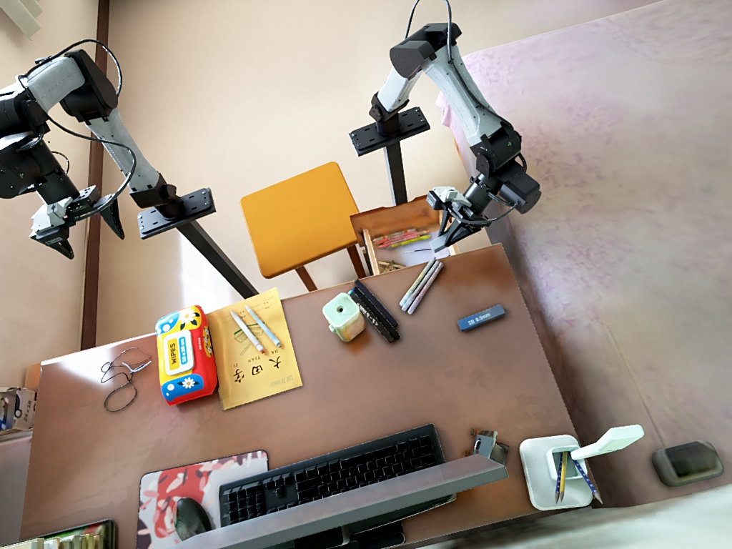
Please tell me the depth of the dark rounded case at (705, 461) as seen from the camera. Reply in plain English. Answer: 1.09 metres.
Which is farther from the spot the photo was taken from, the spot at (673, 75) or the spot at (241, 354)? Reply in plain English. Answer: The spot at (673, 75) is farther.
Tell me the distance from the camera to the yellow notebook at (246, 369). Reply in plain English. Answer: It's 1.11 metres away.
I need to know which of the stool at (294, 214) and the wooden drawer at (387, 218) is farther from the camera. Reply in plain English. Answer: The stool is further away.
